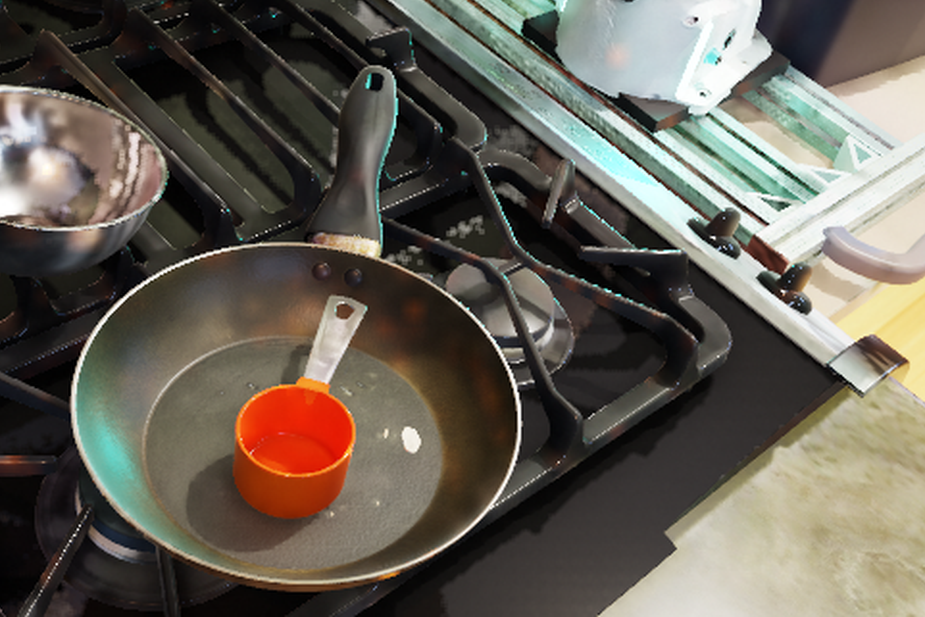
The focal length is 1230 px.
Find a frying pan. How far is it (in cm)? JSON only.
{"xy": [400, 512], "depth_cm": 57.3}
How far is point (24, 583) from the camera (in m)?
0.57
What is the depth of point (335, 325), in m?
0.61
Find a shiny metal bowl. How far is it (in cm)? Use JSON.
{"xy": [37, 148], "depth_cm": 67.2}
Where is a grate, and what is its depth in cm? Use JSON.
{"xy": [689, 323], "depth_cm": 77.5}
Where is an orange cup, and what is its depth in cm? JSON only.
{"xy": [289, 439], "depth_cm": 58.7}
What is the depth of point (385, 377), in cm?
63.1
